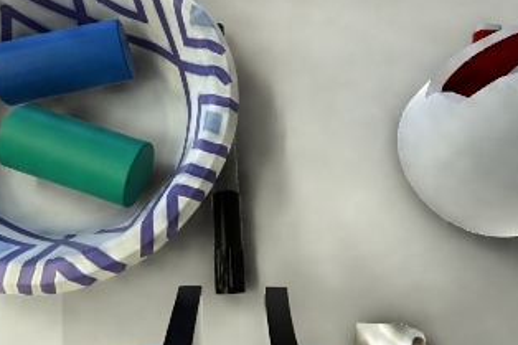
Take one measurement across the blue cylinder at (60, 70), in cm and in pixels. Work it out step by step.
True size: about 2.8 cm
Opposite edges: (52, 31), (65, 93)
Apparent size = sqrt((65 - 52)^2 + (93 - 31)^2) = 63 px
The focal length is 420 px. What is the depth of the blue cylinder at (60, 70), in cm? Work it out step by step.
Distance = focal length * true size / apparent size = 420 * 2.8 / 63 = 18.7 cm
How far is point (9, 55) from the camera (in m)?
0.183
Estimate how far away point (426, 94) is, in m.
0.172
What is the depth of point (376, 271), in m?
0.182
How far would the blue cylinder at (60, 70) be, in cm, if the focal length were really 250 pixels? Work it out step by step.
Distance = focal length * true size / apparent size = 250 * 2.8 / 63 = 11.1 cm
